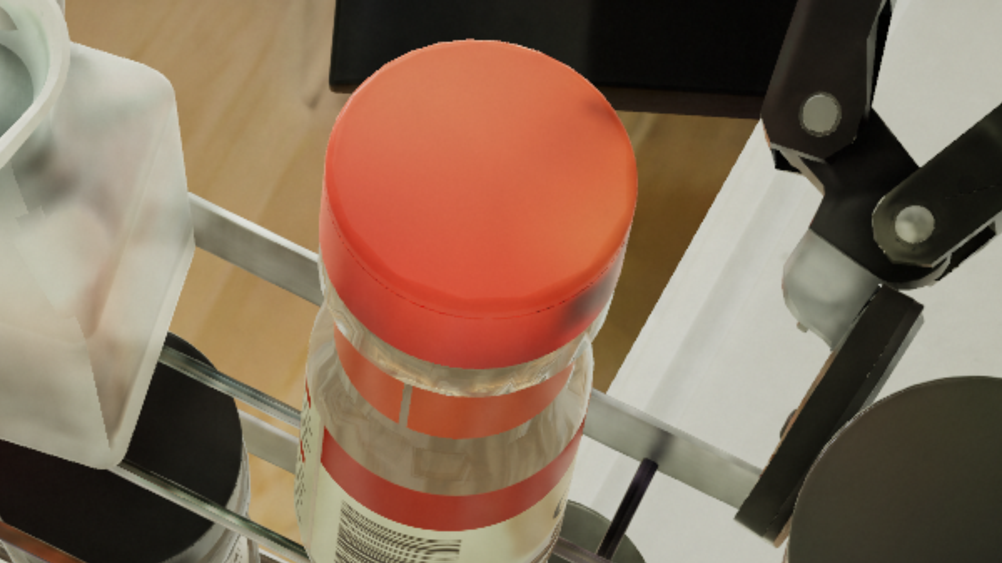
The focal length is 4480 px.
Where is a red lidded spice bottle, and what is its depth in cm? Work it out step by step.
Position in the image: (414, 440)
Opposite edges: (300, 423), (574, 470)
Apparent size = sqrt((574 - 300)^2 + (470 - 423)^2) = 278 px
Actual size ≈ 4.3 cm
Distance from the camera = focal length * actual size / apparent size = 4480 * 4.3 / 278 = 69.3 cm
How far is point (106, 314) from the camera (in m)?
0.662
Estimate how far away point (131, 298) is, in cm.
68.3
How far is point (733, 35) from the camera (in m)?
2.339
